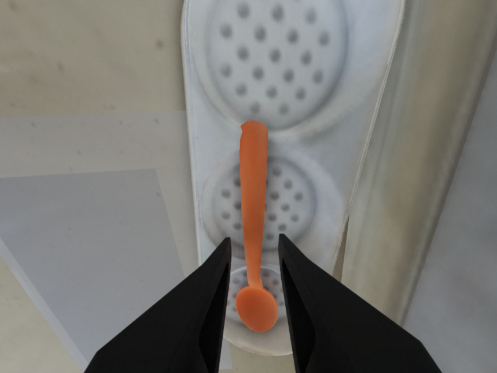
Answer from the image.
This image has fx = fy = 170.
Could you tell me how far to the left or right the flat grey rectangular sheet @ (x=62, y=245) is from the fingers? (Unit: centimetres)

13.6 to the left

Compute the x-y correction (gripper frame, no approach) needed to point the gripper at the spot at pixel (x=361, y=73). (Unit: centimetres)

5.2 to the right, 9.3 up

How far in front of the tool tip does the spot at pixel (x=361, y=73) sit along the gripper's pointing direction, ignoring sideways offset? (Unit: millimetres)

17

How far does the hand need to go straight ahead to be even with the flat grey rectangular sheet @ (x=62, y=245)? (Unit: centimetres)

0.9

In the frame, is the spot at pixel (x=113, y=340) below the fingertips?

yes

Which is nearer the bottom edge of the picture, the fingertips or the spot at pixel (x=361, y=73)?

the fingertips

